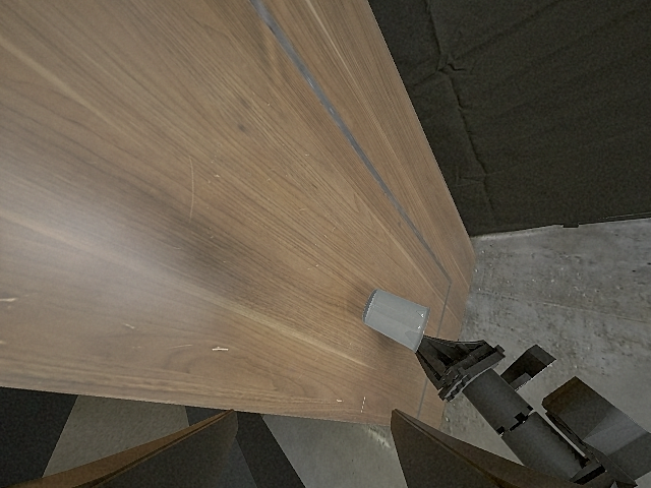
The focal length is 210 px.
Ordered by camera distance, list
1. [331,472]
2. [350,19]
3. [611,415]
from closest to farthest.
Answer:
[611,415], [350,19], [331,472]

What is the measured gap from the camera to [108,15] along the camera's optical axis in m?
0.19

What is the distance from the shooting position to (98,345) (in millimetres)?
189

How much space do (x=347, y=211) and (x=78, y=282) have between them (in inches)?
13.77

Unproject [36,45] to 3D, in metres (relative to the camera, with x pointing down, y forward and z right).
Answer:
(-0.156, 0.162, -0.228)

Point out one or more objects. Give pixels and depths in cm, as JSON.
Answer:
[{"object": "measuring cup", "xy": [399, 325], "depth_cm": 32.1}]

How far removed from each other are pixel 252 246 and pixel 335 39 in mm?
392

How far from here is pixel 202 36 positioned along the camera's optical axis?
23.4 cm

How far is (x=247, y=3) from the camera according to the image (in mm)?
265

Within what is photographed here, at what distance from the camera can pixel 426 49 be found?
0.51 meters

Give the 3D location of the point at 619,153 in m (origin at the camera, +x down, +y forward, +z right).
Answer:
(-0.255, 0.577, 0.825)

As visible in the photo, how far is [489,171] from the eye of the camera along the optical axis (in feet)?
2.38

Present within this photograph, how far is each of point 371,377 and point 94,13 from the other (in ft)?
2.15

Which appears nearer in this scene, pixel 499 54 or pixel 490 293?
pixel 499 54

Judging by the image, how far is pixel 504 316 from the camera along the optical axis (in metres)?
0.80

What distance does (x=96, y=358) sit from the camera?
0.19 m

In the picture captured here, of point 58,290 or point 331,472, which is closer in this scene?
point 58,290

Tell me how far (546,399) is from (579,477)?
0.07 metres
